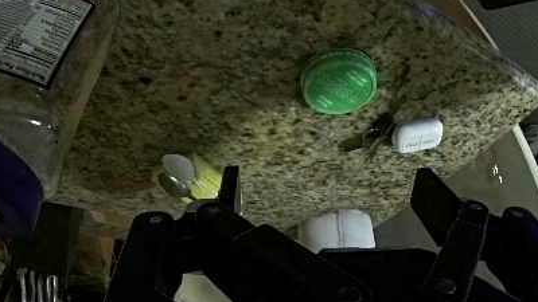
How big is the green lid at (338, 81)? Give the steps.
Physical span ~ 7.0 cm
Edges: (298, 81), (376, 81)
Span in pixels = 376 - 298 = 78 px
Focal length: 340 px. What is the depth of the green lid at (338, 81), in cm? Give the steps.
Distance from the camera = focal length * physical span / span in pixels = 340 * 7.0 / 78 = 30.5 cm
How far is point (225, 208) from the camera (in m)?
0.113
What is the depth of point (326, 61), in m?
0.276
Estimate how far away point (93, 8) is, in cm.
19.6
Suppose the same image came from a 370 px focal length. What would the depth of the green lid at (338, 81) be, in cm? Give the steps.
Distance from the camera = focal length * physical span / span in pixels = 370 * 7.0 / 78 = 33.2 cm
